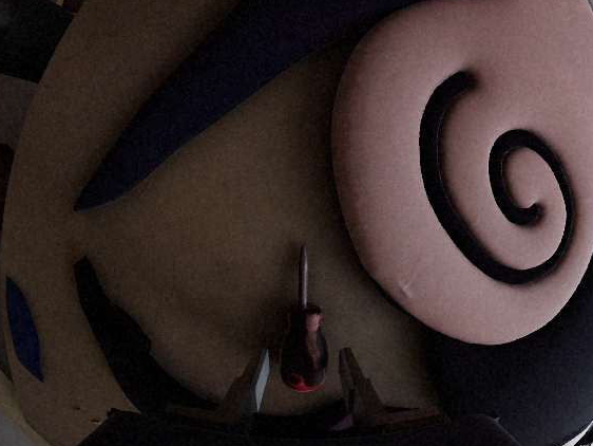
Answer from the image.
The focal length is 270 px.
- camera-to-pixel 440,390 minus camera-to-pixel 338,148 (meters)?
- 0.029 metres
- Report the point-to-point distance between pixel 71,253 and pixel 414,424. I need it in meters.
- 0.264 metres
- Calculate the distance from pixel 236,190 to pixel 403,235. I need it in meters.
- 0.103 metres
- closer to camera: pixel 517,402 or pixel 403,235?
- pixel 403,235
